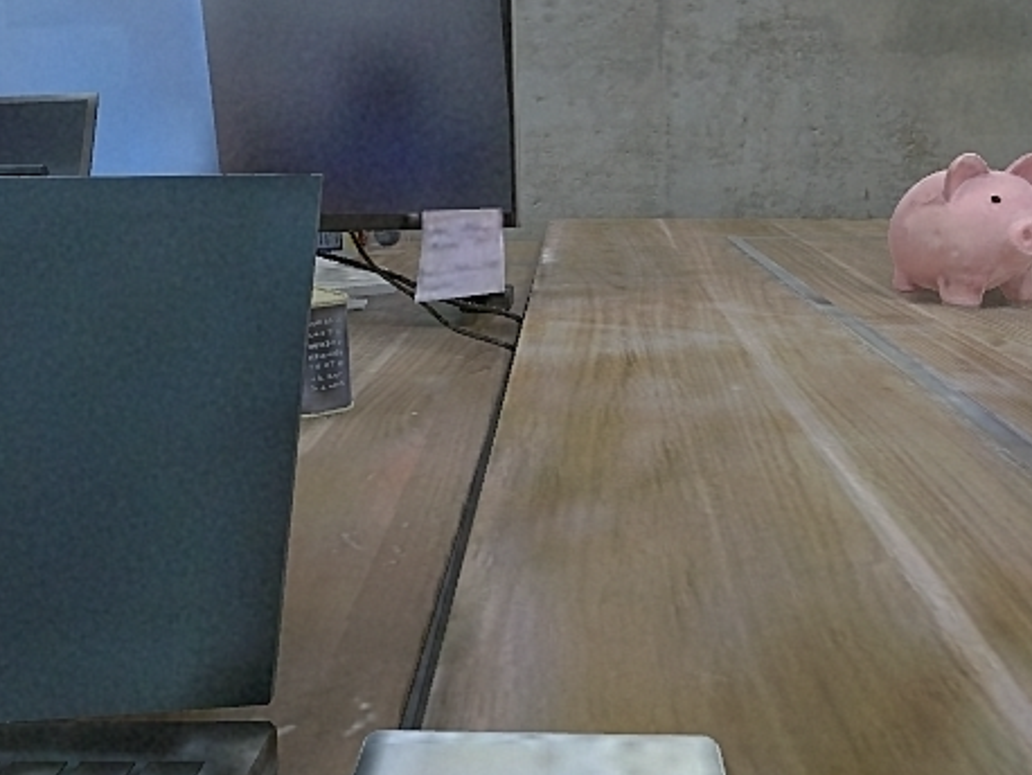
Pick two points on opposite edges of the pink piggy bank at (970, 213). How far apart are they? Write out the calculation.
Actual span ≈ 13.1 cm
Edges: (970, 153), (970, 306)
Span in pixels = 306 - 153 = 153 px
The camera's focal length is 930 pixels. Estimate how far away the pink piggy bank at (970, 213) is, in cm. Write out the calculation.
Distance = focal length · actual span / span in pixels = 930 · 13.1 / 153 = 79.6 cm
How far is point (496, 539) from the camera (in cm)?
37.6
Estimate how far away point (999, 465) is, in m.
0.450
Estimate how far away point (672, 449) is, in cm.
47.4
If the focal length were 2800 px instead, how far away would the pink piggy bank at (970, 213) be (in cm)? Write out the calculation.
Distance = focal length · actual span / span in pixels = 2800 · 13.1 / 153 = 239.7 cm
